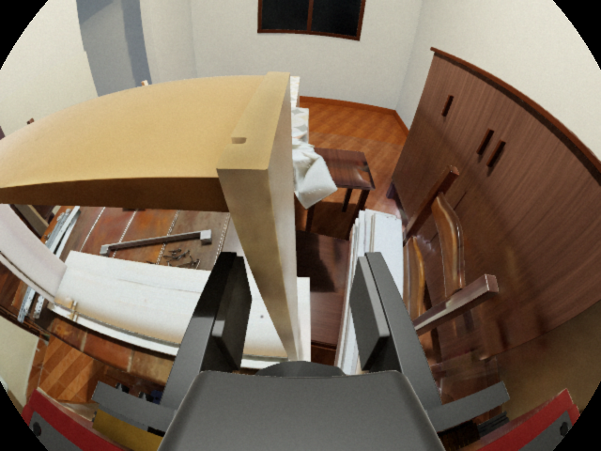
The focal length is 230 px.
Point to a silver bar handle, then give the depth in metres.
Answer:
(106, 251), 0.393 metres

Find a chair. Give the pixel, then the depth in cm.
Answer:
[455,295], 37.4 cm

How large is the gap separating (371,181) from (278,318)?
1077 mm

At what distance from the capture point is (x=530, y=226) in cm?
47.5

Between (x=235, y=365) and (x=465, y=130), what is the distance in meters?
1.14

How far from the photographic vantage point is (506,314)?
20.80 inches

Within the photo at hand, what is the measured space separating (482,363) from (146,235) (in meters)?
1.73

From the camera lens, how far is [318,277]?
2.502 feet

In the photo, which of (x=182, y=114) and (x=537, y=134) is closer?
(x=182, y=114)

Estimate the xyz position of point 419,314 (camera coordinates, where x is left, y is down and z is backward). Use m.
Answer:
(-0.308, 0.230, -0.521)

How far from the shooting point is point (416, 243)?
0.66 m

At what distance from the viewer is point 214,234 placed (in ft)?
1.52

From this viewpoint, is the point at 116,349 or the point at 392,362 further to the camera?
the point at 116,349

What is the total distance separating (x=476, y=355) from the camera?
2.036ft

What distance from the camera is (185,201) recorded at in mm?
60

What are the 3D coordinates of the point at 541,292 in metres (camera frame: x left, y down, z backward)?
(-0.708, 0.197, -0.400)

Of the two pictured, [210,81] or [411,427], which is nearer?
[411,427]

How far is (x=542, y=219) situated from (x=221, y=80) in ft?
2.72

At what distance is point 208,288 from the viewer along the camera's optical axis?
71 mm
